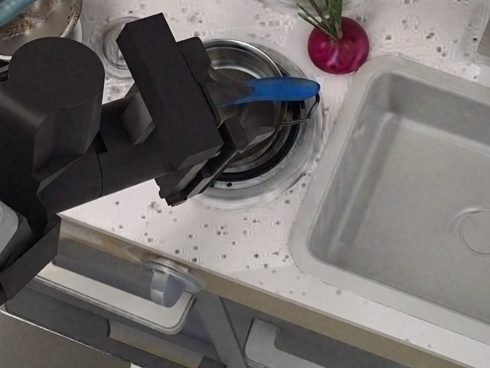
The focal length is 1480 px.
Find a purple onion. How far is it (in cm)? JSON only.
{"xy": [342, 41], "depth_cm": 112.3}
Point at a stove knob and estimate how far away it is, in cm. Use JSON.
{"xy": [163, 285], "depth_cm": 113.3}
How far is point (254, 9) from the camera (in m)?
1.160
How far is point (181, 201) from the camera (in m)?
1.008
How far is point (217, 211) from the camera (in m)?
1.110
